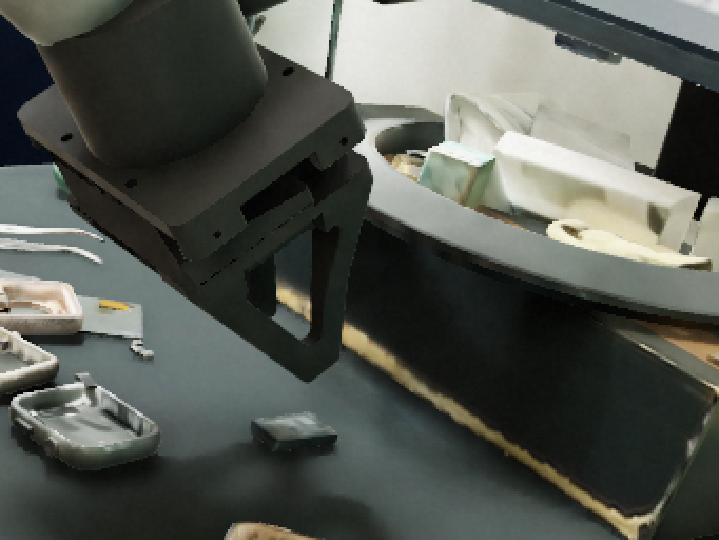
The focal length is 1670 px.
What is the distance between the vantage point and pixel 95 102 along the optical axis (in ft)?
1.497

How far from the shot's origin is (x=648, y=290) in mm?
565

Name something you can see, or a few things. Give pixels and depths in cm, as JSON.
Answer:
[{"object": "small dark battery", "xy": [296, 433], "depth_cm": 55.8}, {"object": "white rectangular bar", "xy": [637, 203], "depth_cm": 63.7}]

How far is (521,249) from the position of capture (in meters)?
0.569

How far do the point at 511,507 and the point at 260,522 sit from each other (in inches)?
3.58

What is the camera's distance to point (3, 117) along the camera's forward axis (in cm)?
83.5

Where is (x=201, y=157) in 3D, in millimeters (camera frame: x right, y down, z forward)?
(-44, -31, 464)

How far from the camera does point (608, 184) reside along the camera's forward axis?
63.9cm

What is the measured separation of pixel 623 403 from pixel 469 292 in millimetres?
80

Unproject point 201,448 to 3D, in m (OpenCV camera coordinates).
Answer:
(-0.052, 0.059, 0.546)

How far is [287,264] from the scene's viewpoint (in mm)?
680

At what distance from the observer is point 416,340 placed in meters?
0.621

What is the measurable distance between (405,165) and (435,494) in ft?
0.569

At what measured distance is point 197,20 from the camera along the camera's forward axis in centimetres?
44.8
